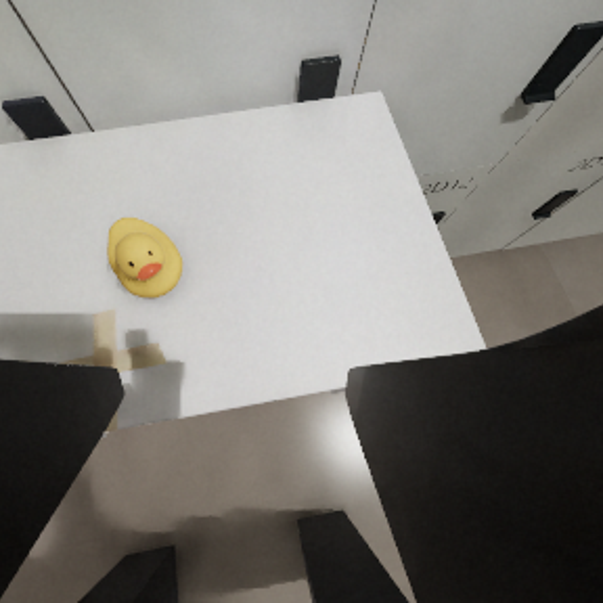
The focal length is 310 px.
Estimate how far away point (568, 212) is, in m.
0.99
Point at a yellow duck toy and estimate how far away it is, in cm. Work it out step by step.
Location: (147, 252)
Edges: (106, 257), (181, 257)
Span in the image = 181 - 106 = 75 px
Actual span ~ 7.9 cm
Distance from the camera = focal length * actual span / span in the image = 310 * 7.9 / 75 = 32.7 cm
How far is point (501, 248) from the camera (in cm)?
118.6
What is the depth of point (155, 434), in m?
1.01
